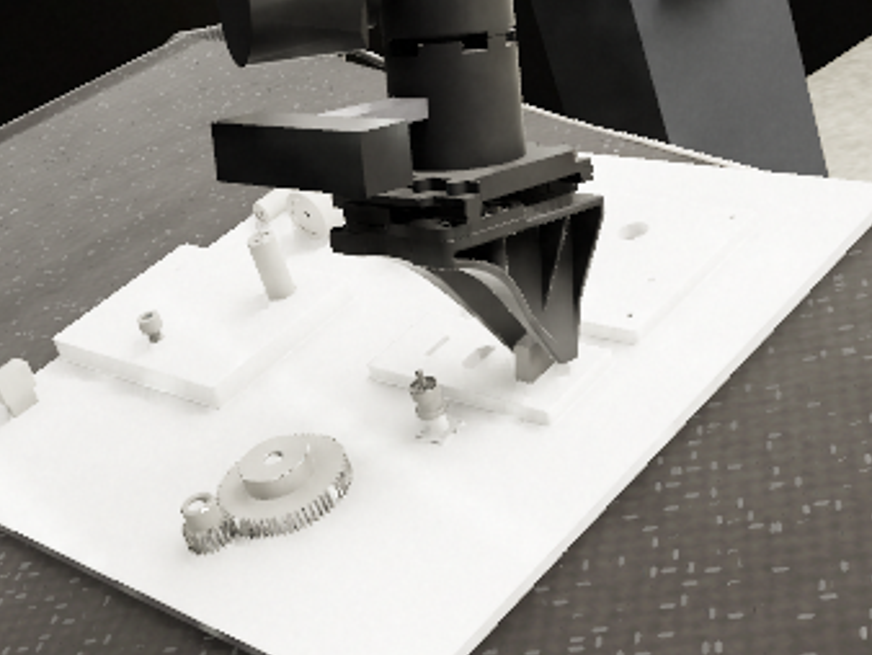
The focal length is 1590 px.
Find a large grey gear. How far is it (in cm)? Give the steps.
Pixel: (290, 480)
Opposite edges: (227, 512), (345, 454)
Apparent size = sqrt((345 - 227)^2 + (512 - 454)^2) = 131 px
True size: about 5.8 cm
Distance from the camera = focal length * true size / apparent size = 1590 * 5.8 / 131 = 70.4 cm
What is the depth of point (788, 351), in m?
0.707
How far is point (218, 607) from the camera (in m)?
0.666
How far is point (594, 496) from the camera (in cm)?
65.1
